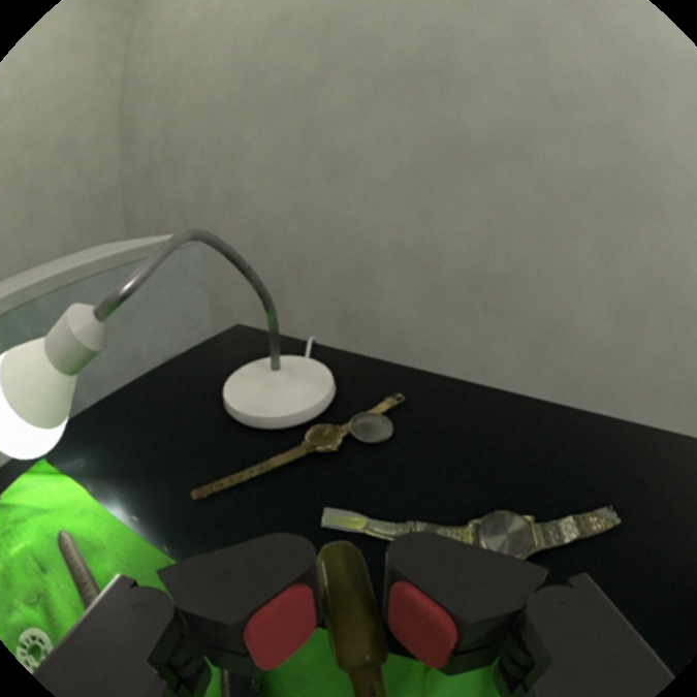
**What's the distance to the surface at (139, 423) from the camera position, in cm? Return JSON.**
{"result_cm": 27.4}

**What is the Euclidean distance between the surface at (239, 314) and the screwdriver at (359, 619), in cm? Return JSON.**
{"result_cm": 121.0}

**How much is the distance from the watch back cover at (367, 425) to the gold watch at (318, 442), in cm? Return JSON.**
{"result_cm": 4.9}

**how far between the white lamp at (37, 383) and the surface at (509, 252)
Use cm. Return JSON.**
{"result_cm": 81.1}

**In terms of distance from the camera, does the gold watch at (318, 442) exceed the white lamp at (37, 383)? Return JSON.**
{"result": true}

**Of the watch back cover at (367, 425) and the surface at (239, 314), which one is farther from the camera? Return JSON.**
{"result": "surface at (239, 314)"}

